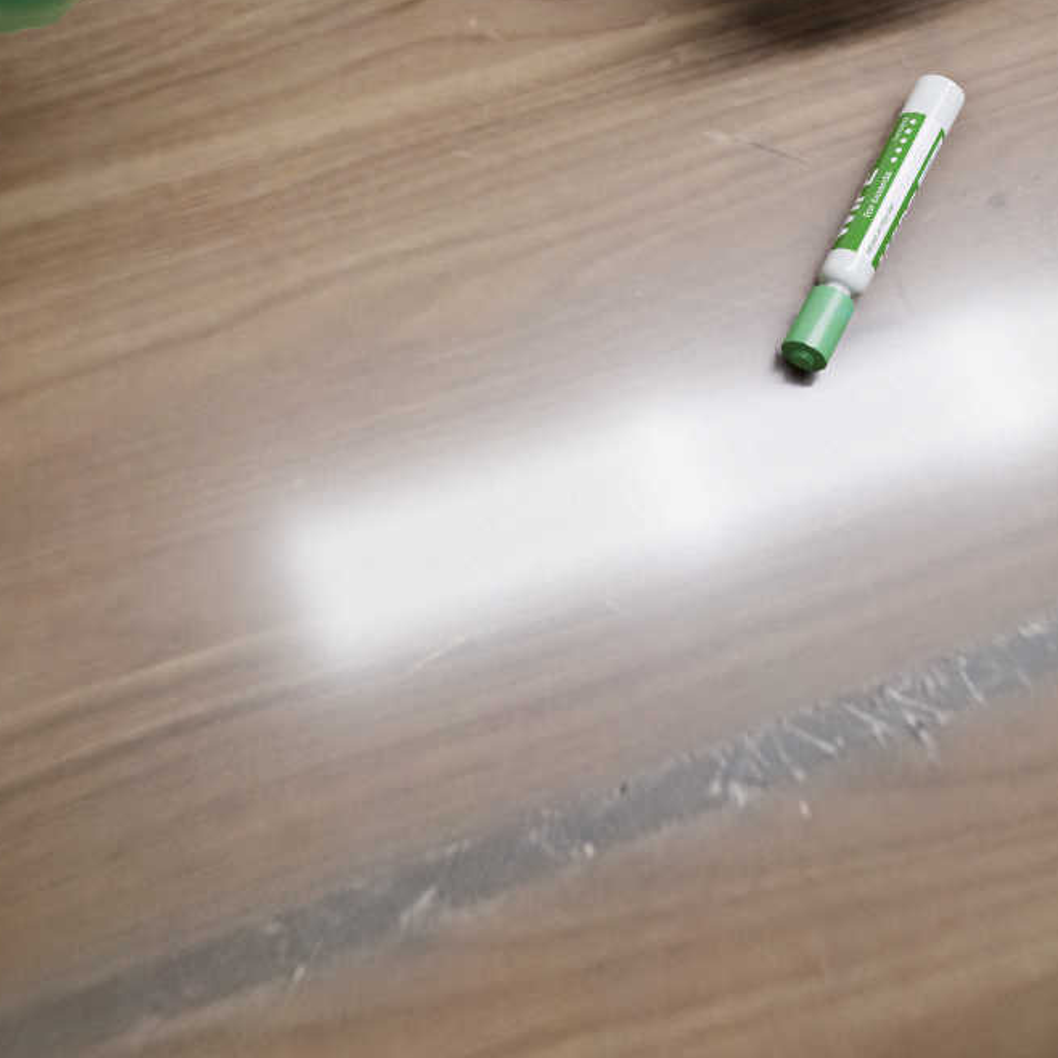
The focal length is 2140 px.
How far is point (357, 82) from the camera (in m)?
0.760
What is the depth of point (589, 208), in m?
0.746
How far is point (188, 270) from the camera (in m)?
0.722
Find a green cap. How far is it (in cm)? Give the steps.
Location: (822, 338)
Edge pixels: (798, 366), (837, 289)
Apparent size = √((837 − 798)² + (366 − 289)²) = 86 px
Physical size ≈ 2.9 cm
Distance = focal length × physical size ÷ apparent size = 2140 × 2.9 ÷ 86 = 72.2 cm
